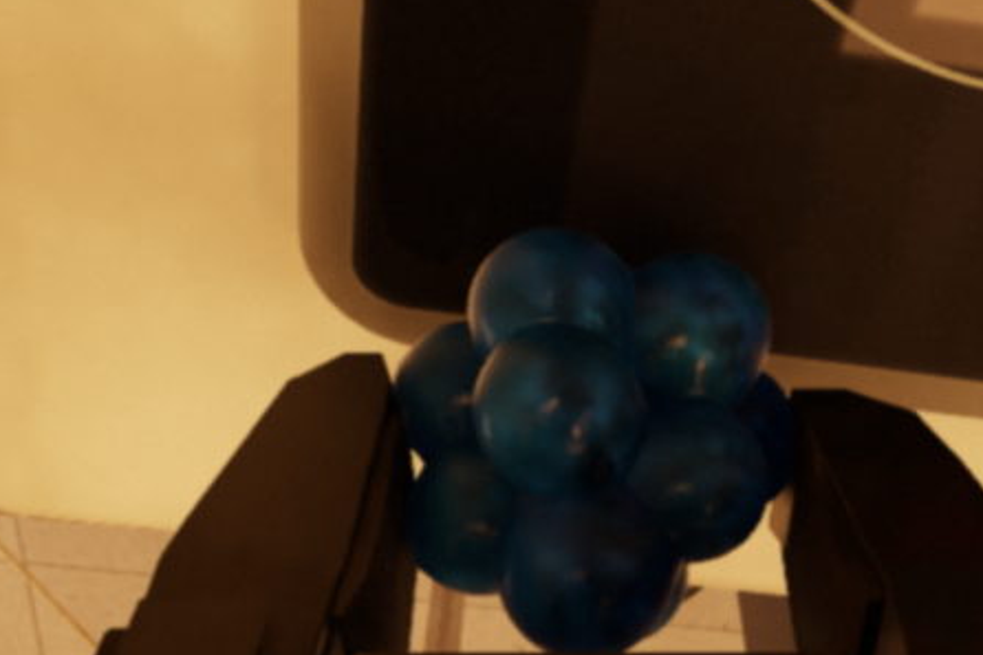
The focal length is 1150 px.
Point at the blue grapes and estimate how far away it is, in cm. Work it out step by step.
Pixel: (664, 466)
Edge pixels: (453, 590), (733, 262)
Size in the image = sqrt((733 - 453)^2 + (590 - 262)^2) = 431 px
Real size: about 4.4 cm
Distance = focal length * real size / size in the image = 1150 * 4.4 / 431 = 11.7 cm
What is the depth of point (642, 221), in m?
0.15
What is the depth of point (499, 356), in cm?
10.8
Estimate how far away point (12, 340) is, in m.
0.16
